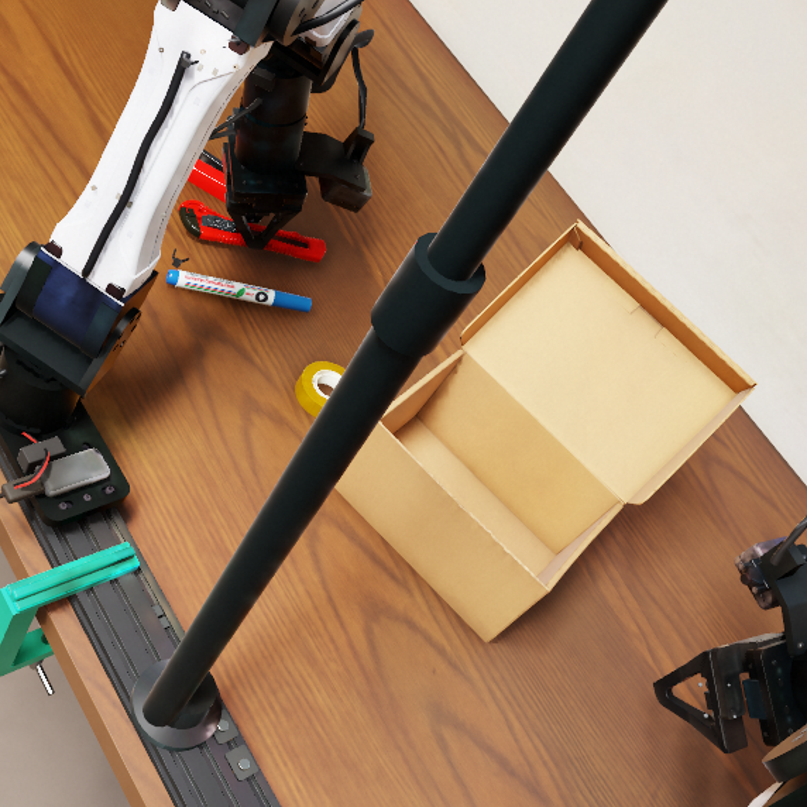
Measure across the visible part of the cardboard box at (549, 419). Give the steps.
Real size ~ 30.7 cm
Opposite edges: (407, 562), (669, 300)
Size in the image = sqrt((669 - 407)**2 + (562 - 300)**2) = 371 px
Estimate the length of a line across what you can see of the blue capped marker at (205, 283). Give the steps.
Real size ~ 10.2 cm
Opposite edges: (166, 276), (273, 297)
Size in the image = sqrt((273 - 166)**2 + (297 - 276)**2) = 109 px
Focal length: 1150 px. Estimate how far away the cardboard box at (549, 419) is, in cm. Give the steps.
Distance from the camera = focal length * real size / size in the image = 1150 * 30.7 / 371 = 95.2 cm
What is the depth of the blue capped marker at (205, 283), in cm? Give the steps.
Distance from the camera = focal length * real size / size in the image = 1150 * 10.2 / 109 = 107.6 cm
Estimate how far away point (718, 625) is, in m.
1.069
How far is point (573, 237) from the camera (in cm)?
98.1
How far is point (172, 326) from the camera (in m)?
1.022
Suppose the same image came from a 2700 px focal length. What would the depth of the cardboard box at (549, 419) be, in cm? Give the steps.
Distance from the camera = focal length * real size / size in the image = 2700 * 30.7 / 371 = 223.4 cm
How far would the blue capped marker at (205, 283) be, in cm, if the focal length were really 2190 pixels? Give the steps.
Distance from the camera = focal length * real size / size in the image = 2190 * 10.2 / 109 = 204.9 cm
